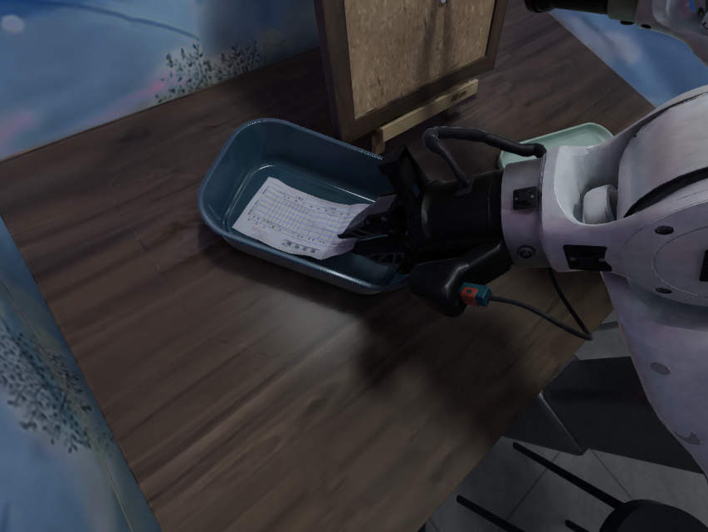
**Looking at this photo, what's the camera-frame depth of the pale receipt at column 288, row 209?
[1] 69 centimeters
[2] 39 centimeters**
2

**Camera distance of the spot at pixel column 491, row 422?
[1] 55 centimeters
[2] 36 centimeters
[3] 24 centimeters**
2

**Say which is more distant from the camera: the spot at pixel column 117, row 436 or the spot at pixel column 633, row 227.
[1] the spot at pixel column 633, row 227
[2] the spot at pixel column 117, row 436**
2

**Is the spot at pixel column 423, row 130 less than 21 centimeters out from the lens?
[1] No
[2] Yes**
1

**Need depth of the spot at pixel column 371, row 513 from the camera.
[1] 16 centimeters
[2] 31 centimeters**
2

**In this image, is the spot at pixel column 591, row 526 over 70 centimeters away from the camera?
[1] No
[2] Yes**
2

